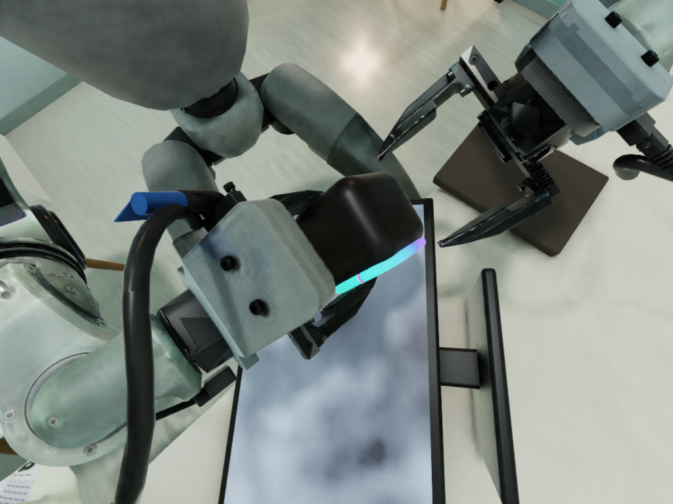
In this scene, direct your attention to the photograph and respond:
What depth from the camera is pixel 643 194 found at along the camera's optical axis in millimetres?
437

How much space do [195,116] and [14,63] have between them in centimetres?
118.4

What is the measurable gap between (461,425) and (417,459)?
103 millimetres

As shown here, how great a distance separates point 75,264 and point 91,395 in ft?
0.41

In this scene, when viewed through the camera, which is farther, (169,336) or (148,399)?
(169,336)

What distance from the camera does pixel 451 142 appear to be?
39.46 inches

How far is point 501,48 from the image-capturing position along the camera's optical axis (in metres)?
1.11

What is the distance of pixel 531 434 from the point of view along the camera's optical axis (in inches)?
14.11

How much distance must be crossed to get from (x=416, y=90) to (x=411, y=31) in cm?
29.1

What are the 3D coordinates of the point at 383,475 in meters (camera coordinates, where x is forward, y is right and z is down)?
(0.300, 0.047, 0.226)

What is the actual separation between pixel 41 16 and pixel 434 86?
27.1 centimetres

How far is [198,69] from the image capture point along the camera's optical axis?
1.105ft

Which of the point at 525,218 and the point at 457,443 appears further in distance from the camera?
the point at 457,443

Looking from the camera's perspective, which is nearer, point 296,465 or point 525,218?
point 525,218

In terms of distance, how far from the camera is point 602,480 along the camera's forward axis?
1.114ft

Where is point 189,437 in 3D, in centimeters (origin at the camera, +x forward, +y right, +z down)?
(38.4, -19.0, 24.0)

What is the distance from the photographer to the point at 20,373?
0.423 ft

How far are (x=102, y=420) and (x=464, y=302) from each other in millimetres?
394

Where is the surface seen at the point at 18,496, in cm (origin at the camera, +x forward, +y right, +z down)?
(37.5, -40.1, 30.9)

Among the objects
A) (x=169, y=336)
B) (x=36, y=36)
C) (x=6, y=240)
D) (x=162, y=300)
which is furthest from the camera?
(x=162, y=300)

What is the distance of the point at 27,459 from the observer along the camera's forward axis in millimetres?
126

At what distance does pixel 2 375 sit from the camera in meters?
0.13

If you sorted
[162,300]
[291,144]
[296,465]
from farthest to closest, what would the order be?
[291,144] > [162,300] > [296,465]
